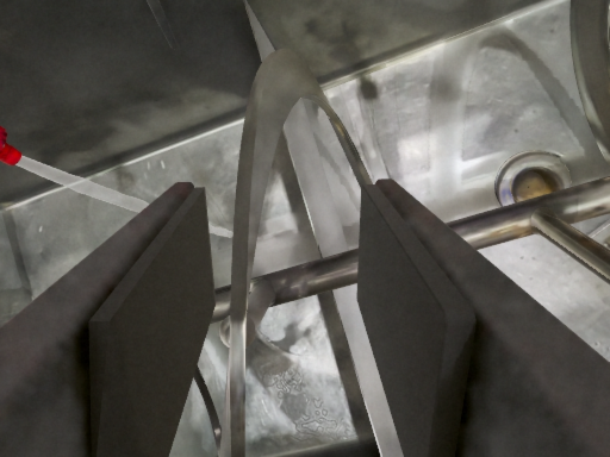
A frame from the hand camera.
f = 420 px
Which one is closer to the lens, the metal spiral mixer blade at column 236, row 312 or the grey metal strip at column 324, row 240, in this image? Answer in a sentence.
Between the grey metal strip at column 324, row 240 and the metal spiral mixer blade at column 236, row 312, the nearer to the camera turns out to be the metal spiral mixer blade.
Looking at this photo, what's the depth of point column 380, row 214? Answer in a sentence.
The camera is separated from point column 380, row 214 by 70 mm.
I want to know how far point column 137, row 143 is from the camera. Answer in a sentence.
In camera coordinates, point column 137, row 143 has a depth of 727 mm.
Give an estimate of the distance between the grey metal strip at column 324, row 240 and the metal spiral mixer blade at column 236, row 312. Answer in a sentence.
The grey metal strip at column 324, row 240 and the metal spiral mixer blade at column 236, row 312 sit about 261 mm from each other.
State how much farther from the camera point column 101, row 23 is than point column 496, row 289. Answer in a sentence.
Behind point column 496, row 289, at a greater camera distance, sits point column 101, row 23, by 381 mm.
